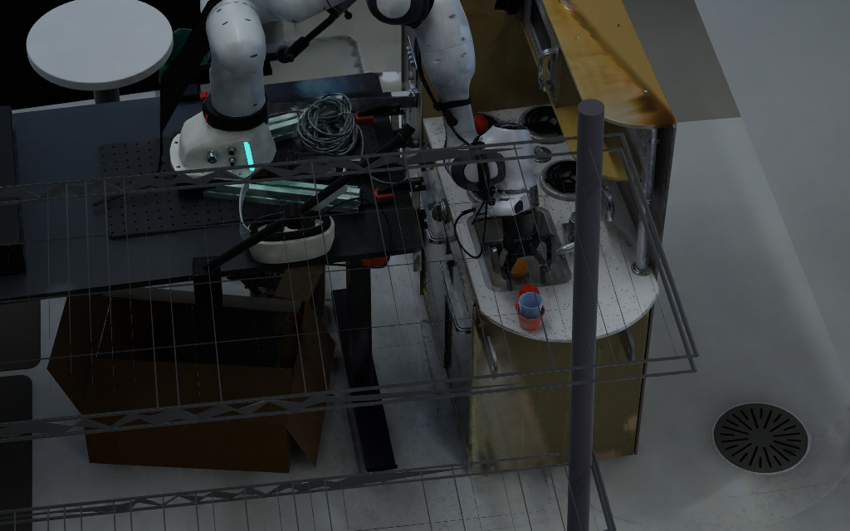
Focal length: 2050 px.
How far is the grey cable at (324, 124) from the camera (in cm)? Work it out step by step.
Physical span ≈ 12.7 cm
Edges: (297, 124), (356, 124)
Span in the image = 356 - 297 = 59 px
Distance = focal length · physical span / span in the image = 2050 · 12.7 / 59 = 441.3 cm
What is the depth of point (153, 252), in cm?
420.5
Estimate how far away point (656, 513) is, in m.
4.616
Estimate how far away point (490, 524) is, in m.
4.590
